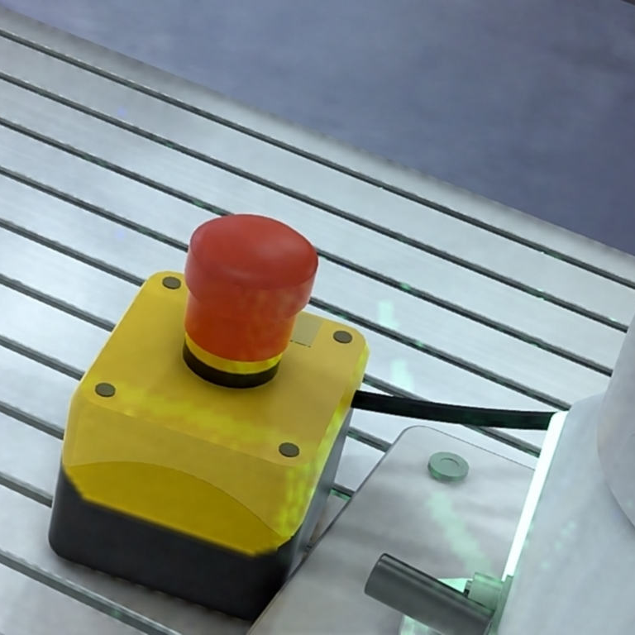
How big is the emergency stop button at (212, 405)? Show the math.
Physical span ≈ 11.6 cm
Opposite edges: (151, 588), (276, 219)
Span in pixels = √((276 - 151)² + (588 - 219)²) = 390 px
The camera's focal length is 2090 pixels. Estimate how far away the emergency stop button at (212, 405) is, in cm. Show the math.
Distance from the camera = focal length · physical span / span in pixels = 2090 · 11.6 / 390 = 62.2 cm
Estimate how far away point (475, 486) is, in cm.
65.6
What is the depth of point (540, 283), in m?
0.794
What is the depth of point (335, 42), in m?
2.520
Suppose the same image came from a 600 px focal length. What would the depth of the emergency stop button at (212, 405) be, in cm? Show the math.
Distance from the camera = focal length · physical span / span in pixels = 600 · 11.6 / 390 = 17.8 cm
